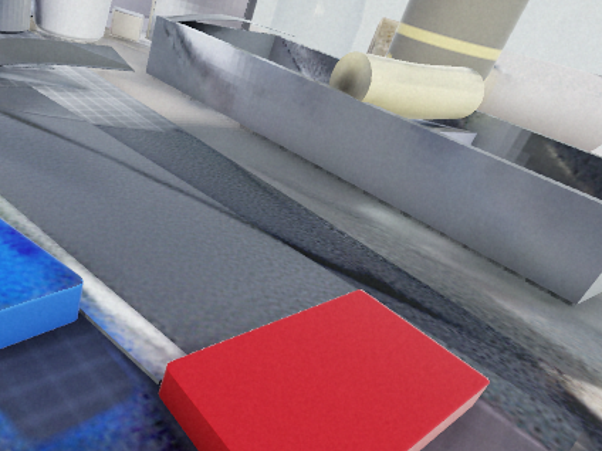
Q1. Could you estimate how far the grey tray seen at [545, 183] is from the camera?
A) 0.547 metres B) 0.275 metres
A1. B)

Q2. Give the depth of the red rectangular block seen at [347, 420] relative to the camera.
A) 0.038 metres B) 0.058 metres C) 0.089 metres D) 0.135 metres
A2. D)

Q3. Is point [208, 202] less than 0.1 metres from the camera?
A) No B) Yes
A3. A)

Q4. What's the camera's distance to point [348, 132]?
A) 0.323 metres B) 0.657 metres C) 0.227 metres D) 0.461 metres
A4. A)

Q5. Check which of point [122, 51] and point [26, 75] is farther from the camera.
A) point [26, 75] B) point [122, 51]
A5. B)

Q6. Quick check: how far is point [348, 132] from the grey tray seen at [545, 183]?
A) 0.156 metres B) 0.043 metres C) 0.102 metres D) 0.066 metres
A6. C)

